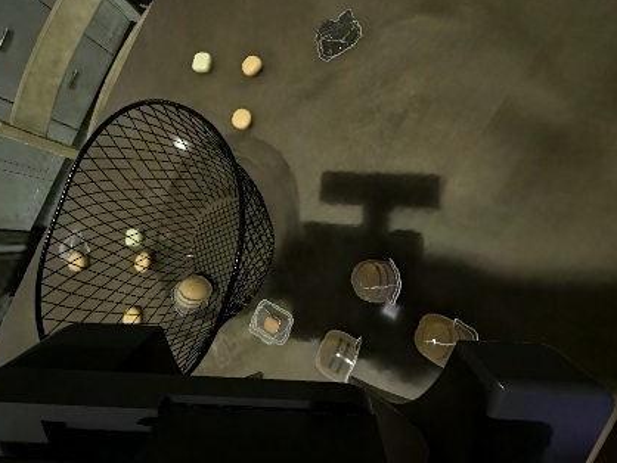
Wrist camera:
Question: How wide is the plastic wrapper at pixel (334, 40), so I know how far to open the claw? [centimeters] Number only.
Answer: 3.3

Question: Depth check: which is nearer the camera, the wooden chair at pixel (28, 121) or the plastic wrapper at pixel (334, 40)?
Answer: plastic wrapper

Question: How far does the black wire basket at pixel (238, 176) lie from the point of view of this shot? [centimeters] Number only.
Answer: 12.7

